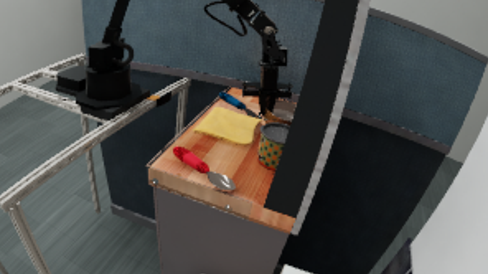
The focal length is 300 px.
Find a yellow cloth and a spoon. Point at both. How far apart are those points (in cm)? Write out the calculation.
Yellow cloth: pixel (243, 126), depth ~ 59.4 cm
Spoon: pixel (225, 182), depth ~ 46.8 cm
Gap across the image ~ 12.4 cm
Depth gap = 59.4 - 46.8 = 12.6 cm
Total distance = sqrt(gap across the image**2 + depth gap**2) = sqrt(12.4**2 + 12.6**2) = 17.7 cm
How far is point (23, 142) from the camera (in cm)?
185.9
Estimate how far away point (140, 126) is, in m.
1.019
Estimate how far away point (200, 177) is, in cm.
47.9
